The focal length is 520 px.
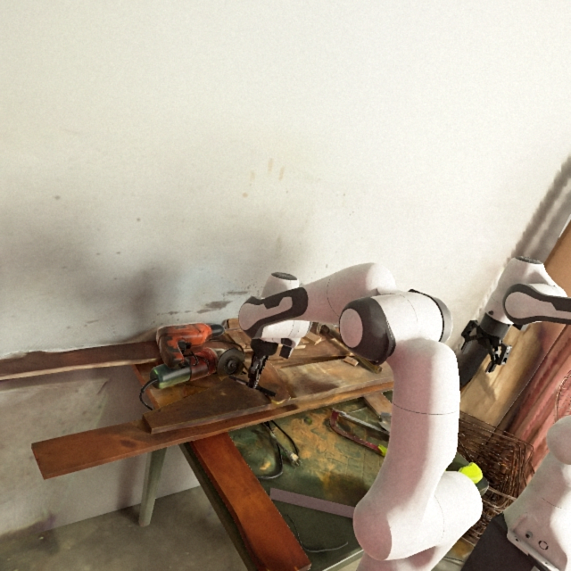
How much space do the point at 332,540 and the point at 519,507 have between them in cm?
51.7

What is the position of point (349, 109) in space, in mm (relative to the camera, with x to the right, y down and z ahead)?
(193, -533, 1585)

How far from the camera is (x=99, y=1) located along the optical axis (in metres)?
1.100

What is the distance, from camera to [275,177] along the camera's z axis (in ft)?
5.114

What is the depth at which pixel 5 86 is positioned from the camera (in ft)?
3.561

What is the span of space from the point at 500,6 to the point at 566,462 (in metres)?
1.419

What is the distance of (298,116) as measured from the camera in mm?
1499

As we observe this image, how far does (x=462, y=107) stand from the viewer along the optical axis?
1856 millimetres

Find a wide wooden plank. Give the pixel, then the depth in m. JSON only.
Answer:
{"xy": [201, 403], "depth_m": 1.408}

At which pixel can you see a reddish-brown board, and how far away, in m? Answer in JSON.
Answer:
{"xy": [263, 525], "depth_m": 1.170}

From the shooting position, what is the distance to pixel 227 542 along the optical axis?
1.929 m

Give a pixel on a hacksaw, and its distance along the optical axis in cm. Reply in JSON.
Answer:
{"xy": [335, 418], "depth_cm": 160.4}

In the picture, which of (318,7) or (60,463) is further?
(318,7)

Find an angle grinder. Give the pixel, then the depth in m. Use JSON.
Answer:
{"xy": [229, 364], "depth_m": 1.573}

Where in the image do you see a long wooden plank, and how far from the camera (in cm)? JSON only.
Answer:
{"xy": [103, 357], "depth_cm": 144.6}

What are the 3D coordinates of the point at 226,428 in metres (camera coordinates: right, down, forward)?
(-0.156, 0.376, 1.378)

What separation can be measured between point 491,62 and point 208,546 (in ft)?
6.520

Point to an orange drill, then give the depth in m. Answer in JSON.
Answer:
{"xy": [172, 338], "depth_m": 1.554}

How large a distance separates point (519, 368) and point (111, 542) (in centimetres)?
193.8

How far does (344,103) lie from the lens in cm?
156.6

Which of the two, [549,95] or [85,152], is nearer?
[85,152]

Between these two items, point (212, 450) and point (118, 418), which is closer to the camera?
point (212, 450)

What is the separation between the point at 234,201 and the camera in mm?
1523
